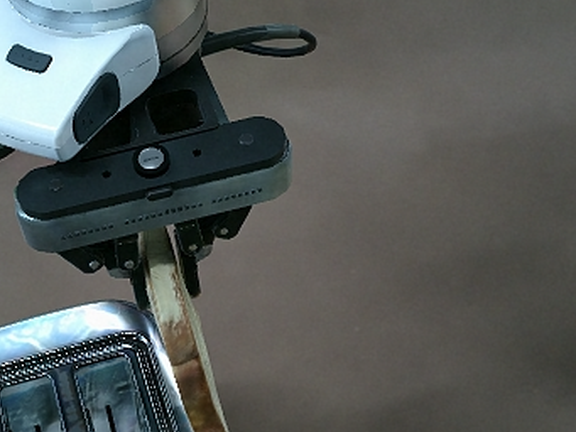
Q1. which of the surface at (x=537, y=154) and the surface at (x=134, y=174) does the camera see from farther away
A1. the surface at (x=537, y=154)

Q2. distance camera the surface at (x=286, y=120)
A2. ~135 cm

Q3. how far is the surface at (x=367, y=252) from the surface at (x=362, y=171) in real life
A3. ~10 cm

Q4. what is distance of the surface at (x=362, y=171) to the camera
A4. ~130 cm

